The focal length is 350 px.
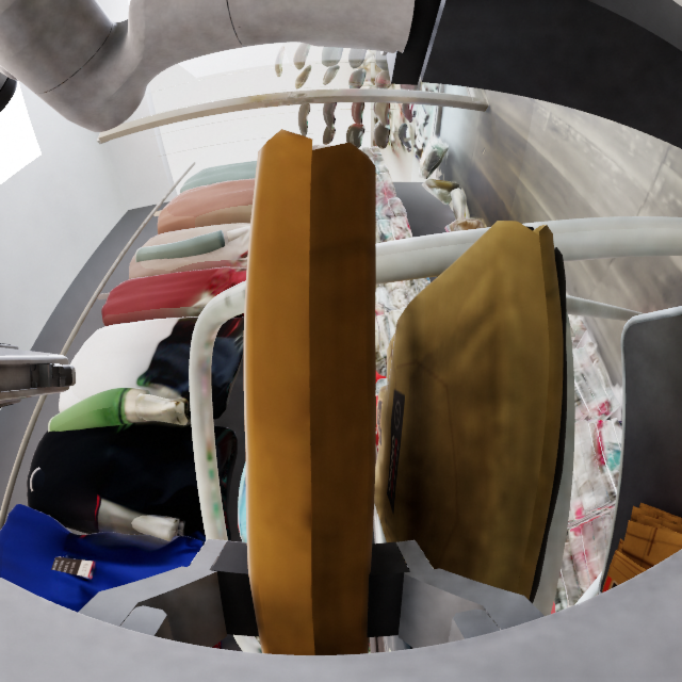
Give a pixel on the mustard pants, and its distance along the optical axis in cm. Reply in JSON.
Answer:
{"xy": [296, 306], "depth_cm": 5.2}

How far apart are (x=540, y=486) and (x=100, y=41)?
0.445 metres

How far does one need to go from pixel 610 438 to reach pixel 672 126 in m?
0.829

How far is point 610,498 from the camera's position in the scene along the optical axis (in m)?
0.631

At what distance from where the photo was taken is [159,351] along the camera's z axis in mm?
1028

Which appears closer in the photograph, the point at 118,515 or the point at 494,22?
the point at 494,22

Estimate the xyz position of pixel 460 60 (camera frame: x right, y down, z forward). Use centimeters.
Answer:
(10.4, -24.4, 22.5)

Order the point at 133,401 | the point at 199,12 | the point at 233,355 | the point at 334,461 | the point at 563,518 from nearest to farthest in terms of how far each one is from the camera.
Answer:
the point at 334,461 → the point at 563,518 → the point at 199,12 → the point at 133,401 → the point at 233,355

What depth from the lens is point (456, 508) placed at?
11.2 centimetres

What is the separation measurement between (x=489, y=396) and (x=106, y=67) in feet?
1.315

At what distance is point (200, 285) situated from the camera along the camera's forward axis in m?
1.247

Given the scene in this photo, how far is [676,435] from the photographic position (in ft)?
0.744

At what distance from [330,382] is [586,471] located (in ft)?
3.121

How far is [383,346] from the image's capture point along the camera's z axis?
0.985 m

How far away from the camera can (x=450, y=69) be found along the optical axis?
0.239 metres

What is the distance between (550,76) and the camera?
0.726 feet

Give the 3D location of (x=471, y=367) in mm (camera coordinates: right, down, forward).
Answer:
(45, 9, 115)

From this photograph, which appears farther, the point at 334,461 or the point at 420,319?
the point at 420,319
